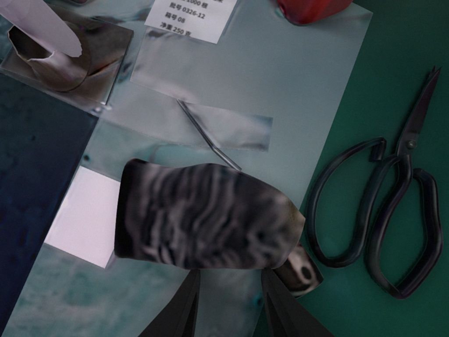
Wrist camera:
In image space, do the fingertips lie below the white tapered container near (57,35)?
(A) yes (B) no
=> (A)
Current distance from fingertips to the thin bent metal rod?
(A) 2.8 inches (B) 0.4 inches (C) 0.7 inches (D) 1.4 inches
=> (A)
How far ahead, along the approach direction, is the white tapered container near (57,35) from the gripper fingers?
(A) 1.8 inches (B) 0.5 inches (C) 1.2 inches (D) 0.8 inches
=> (A)
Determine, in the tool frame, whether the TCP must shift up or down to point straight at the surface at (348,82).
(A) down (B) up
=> (B)
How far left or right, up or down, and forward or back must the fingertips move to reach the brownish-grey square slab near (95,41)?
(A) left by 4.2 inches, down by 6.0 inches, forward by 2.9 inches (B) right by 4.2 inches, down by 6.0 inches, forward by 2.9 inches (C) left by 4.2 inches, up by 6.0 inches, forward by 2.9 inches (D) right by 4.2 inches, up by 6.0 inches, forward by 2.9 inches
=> (C)
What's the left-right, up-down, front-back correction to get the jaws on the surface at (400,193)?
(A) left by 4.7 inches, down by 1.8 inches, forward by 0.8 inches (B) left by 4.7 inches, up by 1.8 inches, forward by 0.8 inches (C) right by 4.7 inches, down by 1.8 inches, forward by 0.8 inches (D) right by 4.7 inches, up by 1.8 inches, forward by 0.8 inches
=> (D)
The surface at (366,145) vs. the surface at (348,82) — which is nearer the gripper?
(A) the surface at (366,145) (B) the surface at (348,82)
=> (A)
